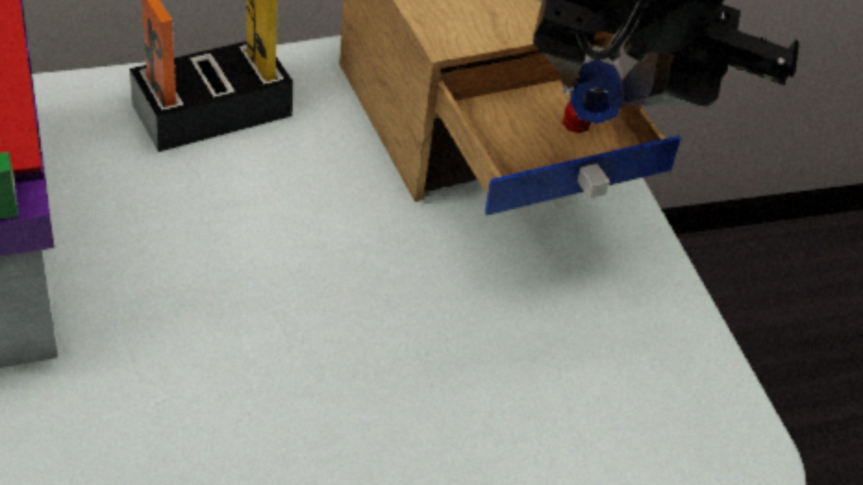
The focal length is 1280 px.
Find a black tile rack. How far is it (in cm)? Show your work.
Position in the image: (202, 113)
Endpoints: (135, 112), (286, 72)
Size in pixels = √((286 − 135)² + (112 − 72)²) = 156 px
True size ≈ 10.0 cm
Distance = focal length × true size ÷ size in pixels = 1280 × 10.0 ÷ 156 = 82.1 cm
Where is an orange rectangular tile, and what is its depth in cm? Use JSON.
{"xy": [160, 84], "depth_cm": 81.0}
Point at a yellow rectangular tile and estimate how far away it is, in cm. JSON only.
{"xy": [263, 26], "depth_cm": 82.2}
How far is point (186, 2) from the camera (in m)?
1.281
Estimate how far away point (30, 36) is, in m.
1.251
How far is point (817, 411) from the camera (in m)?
1.597
